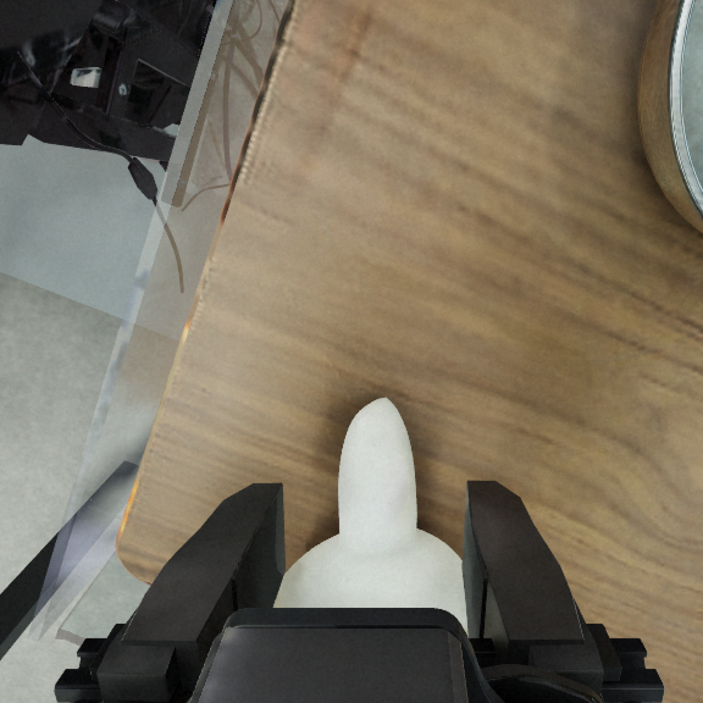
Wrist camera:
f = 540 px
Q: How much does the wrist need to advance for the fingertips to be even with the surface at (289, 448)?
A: 1.4in more.
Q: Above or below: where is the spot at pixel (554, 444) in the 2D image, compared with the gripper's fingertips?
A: In the 2D image, the spot at pixel (554, 444) is above the gripper's fingertips.
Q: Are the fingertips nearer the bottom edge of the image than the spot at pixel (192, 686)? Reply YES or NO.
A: NO.
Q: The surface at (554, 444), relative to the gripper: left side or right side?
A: I'm going with right.
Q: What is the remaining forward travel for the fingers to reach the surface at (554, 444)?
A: About 1.5in, forward only.
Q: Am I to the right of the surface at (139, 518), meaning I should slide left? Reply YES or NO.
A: YES
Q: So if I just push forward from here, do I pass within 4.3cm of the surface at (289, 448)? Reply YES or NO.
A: YES
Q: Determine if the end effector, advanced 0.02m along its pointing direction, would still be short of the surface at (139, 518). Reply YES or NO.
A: YES
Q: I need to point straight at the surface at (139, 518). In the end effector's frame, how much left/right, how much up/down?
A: It's 3.1in to the left and 0.8in down in the gripper's frame.
